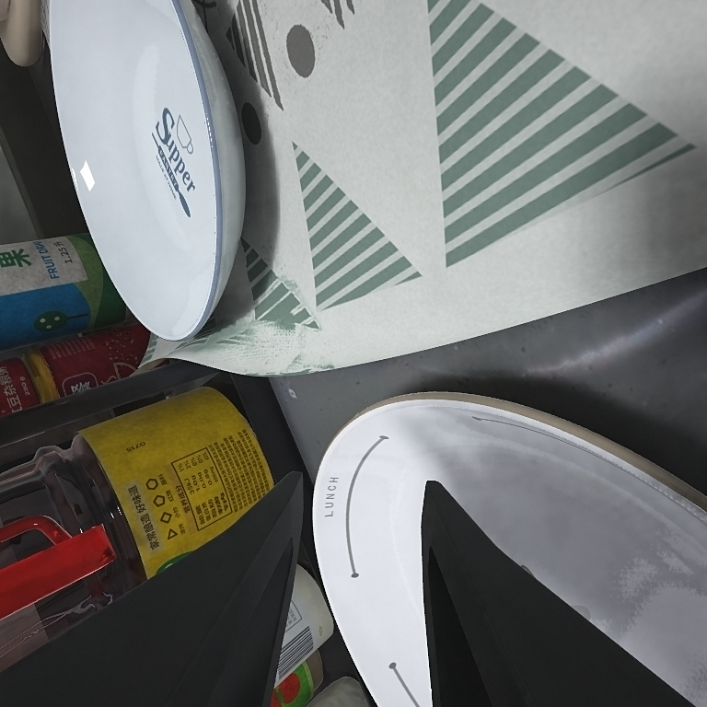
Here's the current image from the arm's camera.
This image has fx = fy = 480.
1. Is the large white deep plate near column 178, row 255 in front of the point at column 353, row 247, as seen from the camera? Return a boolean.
false
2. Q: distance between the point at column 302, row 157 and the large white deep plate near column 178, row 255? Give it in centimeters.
14 cm
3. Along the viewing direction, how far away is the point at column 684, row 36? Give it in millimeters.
99 mm
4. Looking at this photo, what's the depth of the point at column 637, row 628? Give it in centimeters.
14 cm
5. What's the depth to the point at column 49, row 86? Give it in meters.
0.42 m
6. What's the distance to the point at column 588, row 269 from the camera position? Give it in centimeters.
13 cm
